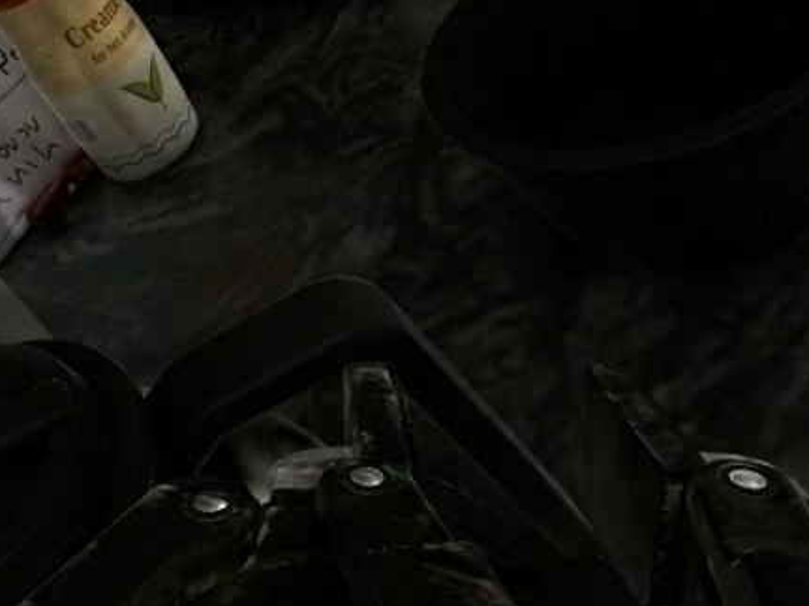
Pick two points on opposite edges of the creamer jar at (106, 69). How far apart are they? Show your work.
Physical size ≈ 7.5 cm
Opposite edges: (50, 107), (151, 39)
Size in the image = √((151 - 50)² + (107 - 39)²) = 122 px
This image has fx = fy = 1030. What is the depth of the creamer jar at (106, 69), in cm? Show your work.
Depth = focal length · physical size / size in the image = 1030 · 7.5 / 122 = 63.3 cm
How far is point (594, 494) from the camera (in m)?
0.160
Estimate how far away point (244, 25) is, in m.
0.752
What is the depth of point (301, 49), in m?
0.688
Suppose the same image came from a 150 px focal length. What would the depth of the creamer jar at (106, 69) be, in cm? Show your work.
Depth = focal length · physical size / size in the image = 150 · 7.5 / 122 = 9.2 cm
